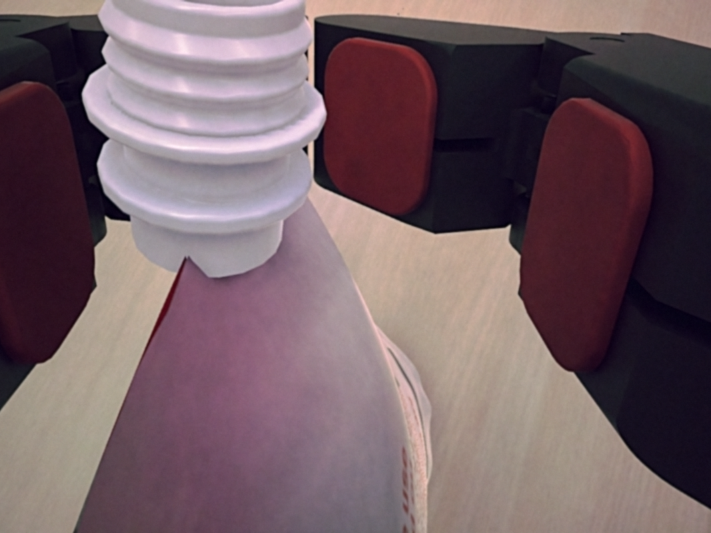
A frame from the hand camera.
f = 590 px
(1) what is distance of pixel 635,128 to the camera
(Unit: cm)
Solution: Approx. 6.6 cm
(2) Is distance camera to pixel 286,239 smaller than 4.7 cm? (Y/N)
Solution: N
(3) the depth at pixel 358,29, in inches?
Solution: Approx. 4.7 in
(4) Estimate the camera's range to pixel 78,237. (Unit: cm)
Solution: Approx. 8.8 cm
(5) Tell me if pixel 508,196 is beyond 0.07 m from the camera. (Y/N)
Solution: Y
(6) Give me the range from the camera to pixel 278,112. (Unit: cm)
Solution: Approx. 5.0 cm
